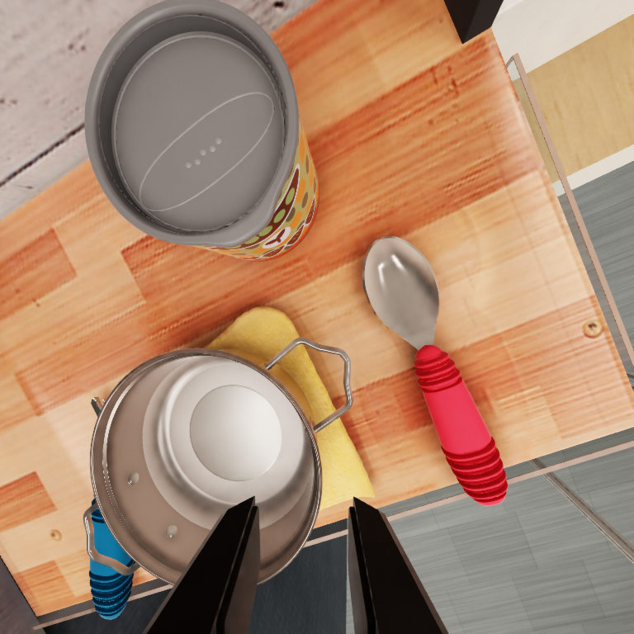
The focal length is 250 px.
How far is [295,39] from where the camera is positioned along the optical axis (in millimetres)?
124

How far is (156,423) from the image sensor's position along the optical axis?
0.138 m

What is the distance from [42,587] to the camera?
0.616 ft

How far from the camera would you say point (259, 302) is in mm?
142

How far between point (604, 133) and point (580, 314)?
0.364m

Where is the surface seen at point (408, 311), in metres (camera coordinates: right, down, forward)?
(0.046, -0.003, 0.128)

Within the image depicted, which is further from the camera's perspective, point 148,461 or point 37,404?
point 37,404

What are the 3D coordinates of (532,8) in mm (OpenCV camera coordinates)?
(176, -253, 209)

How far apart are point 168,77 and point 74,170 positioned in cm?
11.4

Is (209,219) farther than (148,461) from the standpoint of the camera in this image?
No

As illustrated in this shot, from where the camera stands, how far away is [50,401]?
0.167 meters

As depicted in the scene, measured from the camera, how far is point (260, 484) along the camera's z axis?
0.137m

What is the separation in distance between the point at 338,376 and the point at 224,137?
0.116 meters

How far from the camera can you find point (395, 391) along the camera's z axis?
138mm

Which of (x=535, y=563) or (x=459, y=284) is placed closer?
(x=459, y=284)

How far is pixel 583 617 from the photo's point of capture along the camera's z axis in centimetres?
90.4

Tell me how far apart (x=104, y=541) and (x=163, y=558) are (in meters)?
0.076
